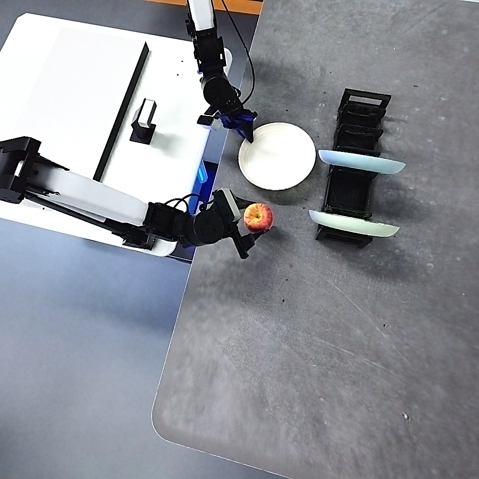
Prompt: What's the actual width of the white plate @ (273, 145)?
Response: It's about 199 mm across.

